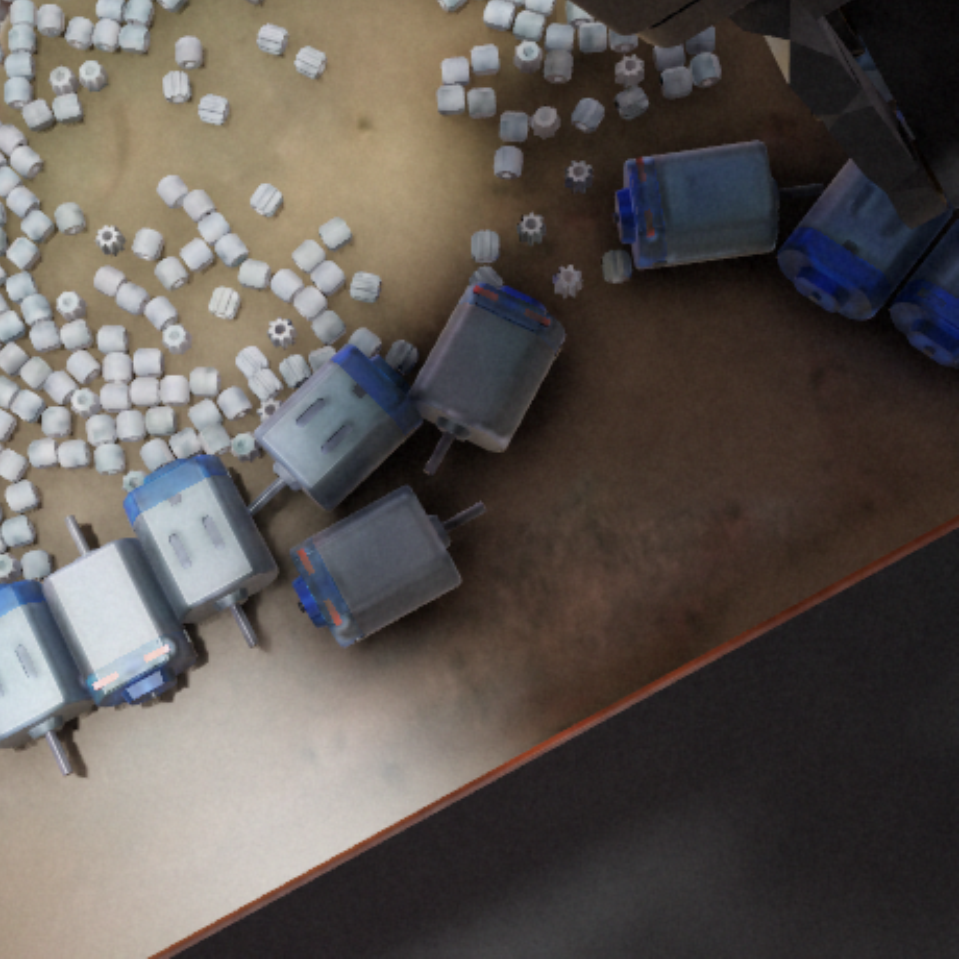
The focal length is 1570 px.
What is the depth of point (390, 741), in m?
0.273
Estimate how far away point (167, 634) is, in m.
0.269
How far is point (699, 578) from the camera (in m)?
0.272
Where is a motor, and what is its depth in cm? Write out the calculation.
Location: (197, 553)
Edges: (163, 465), (254, 647)
Size in pixels = √((254 - 163)² + (647 - 465)²) = 203 px
True size ≈ 3.6 cm
Depth = focal length · true size / size in pixels = 1570 · 3.6 / 203 = 27.8 cm
